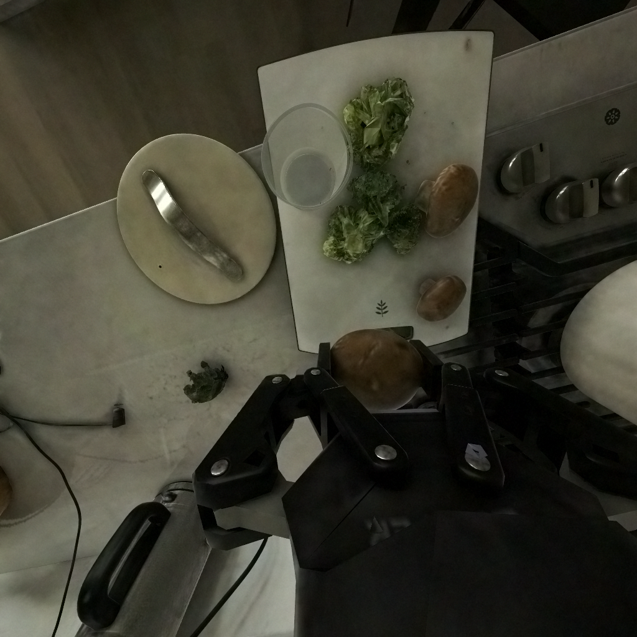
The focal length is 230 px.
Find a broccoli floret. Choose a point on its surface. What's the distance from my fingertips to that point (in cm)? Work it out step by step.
Where the fingertips would meet: pixel (369, 351), depth ~ 16.8 cm
Broccoli floret: pixel (359, 234), depth ~ 22.1 cm
Ahead = object depth - fingertip depth = 22.1 - 16.8 = 5.3 cm
Right of the fingertips ~ 0.4 cm
Down from the fingertips ~ -10.3 cm
Distance = sqrt(ahead**2 + right**2 + down**2) = sqrt(5.3**2 + 0.4**2 + (-10.3)**2) = 11.6 cm
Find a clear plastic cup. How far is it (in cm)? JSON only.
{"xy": [300, 172], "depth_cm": 23.5}
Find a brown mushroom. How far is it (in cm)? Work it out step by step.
Pixel: (455, 196)
Opposite edges: (437, 178), (462, 221)
Span in pixels = sqrt((462 - 437)**2 + (221 - 178)**2) = 50 px
Real span ~ 4.6 cm
Distance from the camera = focal length * real span / span in pixels = 230 * 4.6 / 50 = 21.2 cm
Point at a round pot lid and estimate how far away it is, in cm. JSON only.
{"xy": [165, 215], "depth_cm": 26.6}
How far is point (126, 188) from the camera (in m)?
0.283
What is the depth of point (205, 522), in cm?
7.2
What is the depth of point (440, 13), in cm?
92.8
